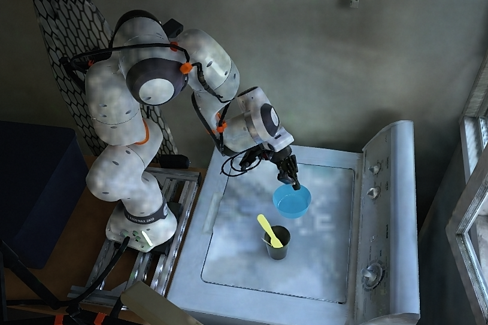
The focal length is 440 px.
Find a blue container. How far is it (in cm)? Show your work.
Location: (293, 201)
Endpoints: (273, 201), (310, 201)
Size in the image = 310 − 273 = 37 px
Real size ≈ 11.7 cm
Distance from the camera = focal length × real size / size in the image = 440 × 11.7 / 37 = 139.1 cm
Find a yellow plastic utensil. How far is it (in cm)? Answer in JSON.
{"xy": [274, 242], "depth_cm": 132.8}
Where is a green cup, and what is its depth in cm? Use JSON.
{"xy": [284, 239], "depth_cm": 135.7}
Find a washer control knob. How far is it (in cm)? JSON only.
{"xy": [368, 275], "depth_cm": 118.6}
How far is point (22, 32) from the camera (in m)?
1.549
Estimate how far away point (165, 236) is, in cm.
137.0
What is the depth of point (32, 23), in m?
1.507
